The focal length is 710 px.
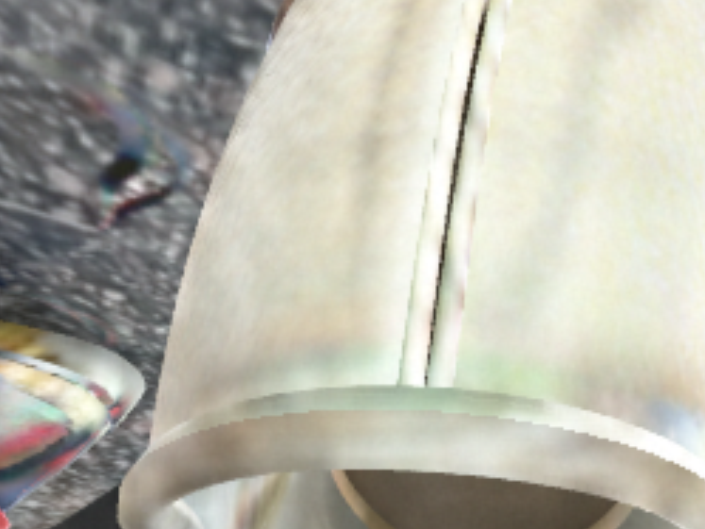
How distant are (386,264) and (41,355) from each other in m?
0.34

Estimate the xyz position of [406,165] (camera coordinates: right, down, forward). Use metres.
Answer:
(0.004, -0.008, 0.053)

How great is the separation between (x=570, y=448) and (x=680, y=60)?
0.04 metres

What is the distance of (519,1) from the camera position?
5.9 cm

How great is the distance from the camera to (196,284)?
6.5 cm

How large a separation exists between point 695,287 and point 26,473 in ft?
1.13

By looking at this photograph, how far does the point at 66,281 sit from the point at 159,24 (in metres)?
0.15

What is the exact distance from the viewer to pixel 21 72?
247 millimetres

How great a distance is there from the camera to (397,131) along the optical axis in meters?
0.06

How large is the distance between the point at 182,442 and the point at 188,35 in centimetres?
19.5

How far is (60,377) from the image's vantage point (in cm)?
35.8

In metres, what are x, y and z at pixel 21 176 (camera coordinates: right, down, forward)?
(-0.123, -0.034, 0.288)

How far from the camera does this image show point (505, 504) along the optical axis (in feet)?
0.78

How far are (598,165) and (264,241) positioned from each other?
27 millimetres

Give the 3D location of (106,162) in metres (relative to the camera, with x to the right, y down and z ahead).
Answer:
(-0.089, -0.038, 0.275)

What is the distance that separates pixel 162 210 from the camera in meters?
0.29

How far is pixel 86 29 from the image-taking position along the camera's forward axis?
0.23m

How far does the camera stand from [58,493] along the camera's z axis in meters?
0.55
